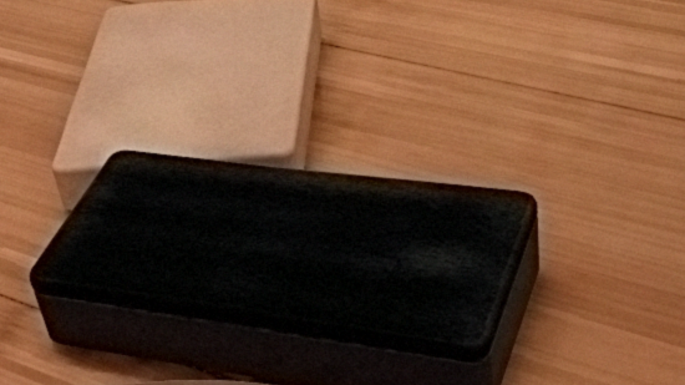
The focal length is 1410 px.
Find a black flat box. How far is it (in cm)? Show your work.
Pixel: (148, 290)
Endpoints: (59, 227), (526, 308)
Size in pixels = sqrt((526 - 59)^2 + (308 - 227)^2) = 474 px
True size ≈ 13.3 cm
Distance = focal length * true size / size in pixels = 1410 * 13.3 / 474 = 39.6 cm
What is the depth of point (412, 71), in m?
0.481
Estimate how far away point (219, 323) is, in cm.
37.4
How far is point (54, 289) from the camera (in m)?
0.391
